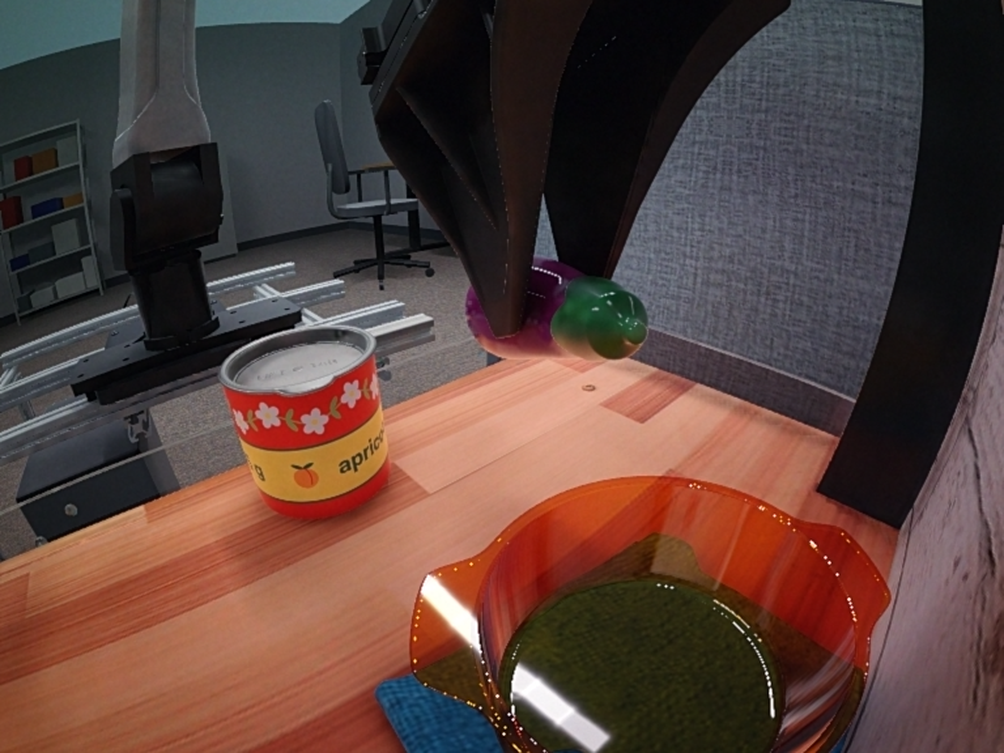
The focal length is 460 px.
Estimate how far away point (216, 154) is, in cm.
25.6
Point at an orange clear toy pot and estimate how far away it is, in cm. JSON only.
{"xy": [717, 669], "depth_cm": 9.5}
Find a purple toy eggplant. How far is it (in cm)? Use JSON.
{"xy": [549, 326], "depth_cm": 12.7}
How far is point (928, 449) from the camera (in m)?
0.123
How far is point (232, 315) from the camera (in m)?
0.344
